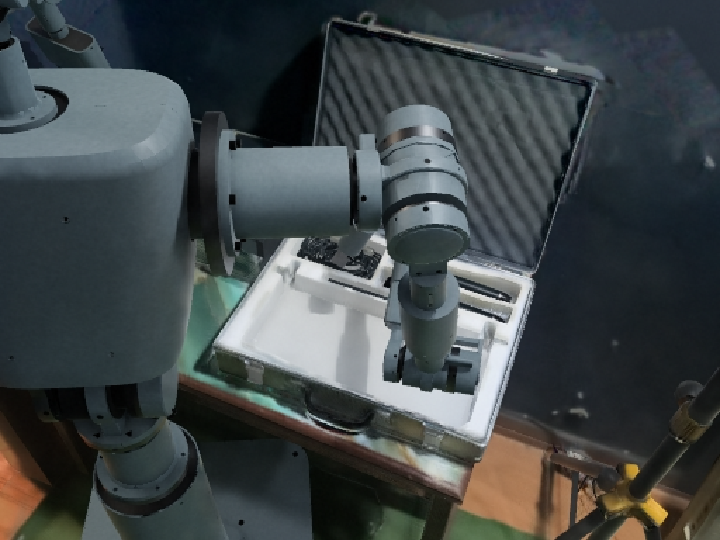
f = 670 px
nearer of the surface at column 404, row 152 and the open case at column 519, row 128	the surface at column 404, row 152
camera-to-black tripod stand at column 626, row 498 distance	130.4cm
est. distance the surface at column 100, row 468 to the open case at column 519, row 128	92.8cm
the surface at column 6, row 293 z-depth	63.6cm
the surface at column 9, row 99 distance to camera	58.4cm
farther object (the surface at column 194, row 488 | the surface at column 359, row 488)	the surface at column 359, row 488
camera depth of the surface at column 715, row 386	101.4cm
